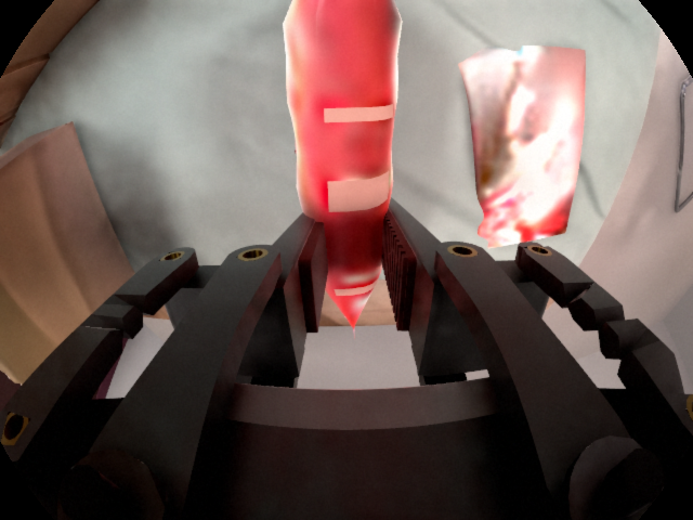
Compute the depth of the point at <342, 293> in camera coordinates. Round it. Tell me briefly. Close to 11 centimeters.
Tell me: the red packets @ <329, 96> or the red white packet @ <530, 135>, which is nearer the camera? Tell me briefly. Going with the red packets.
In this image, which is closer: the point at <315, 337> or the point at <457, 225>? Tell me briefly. Closer: the point at <457, 225>
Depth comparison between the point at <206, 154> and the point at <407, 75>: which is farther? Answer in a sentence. The point at <206, 154> is farther.
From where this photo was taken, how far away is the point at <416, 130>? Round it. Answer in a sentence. I'd estimate 17 centimeters.
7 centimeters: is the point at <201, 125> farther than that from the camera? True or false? True
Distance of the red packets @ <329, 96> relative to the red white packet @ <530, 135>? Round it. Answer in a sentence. That's roughly 18 centimeters.
